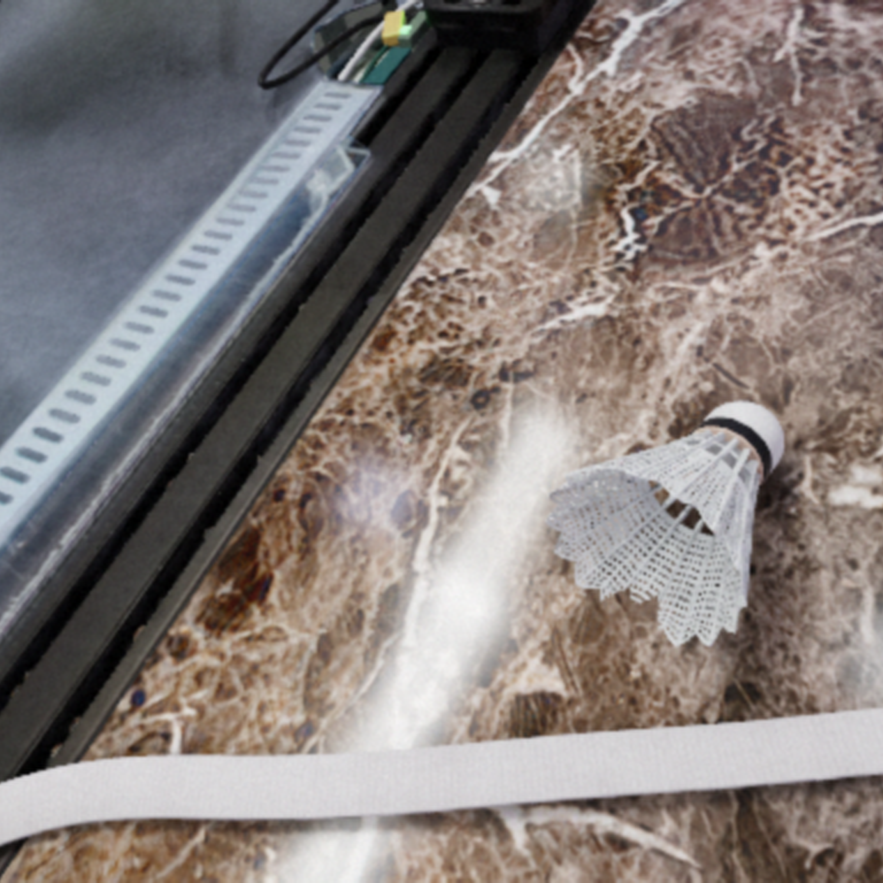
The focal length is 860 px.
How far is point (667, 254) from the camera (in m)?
0.36
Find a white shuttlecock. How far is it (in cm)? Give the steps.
Location: (741, 435)
Edges: (650, 448), (729, 632)
Apparent size = √((729 - 650)² + (632 - 448)²) = 200 px
Actual size ≈ 5.6 cm
Depth = focal length · actual size / apparent size = 860 · 5.6 / 200 = 24.1 cm
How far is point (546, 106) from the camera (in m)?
0.44
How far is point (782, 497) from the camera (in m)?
0.28
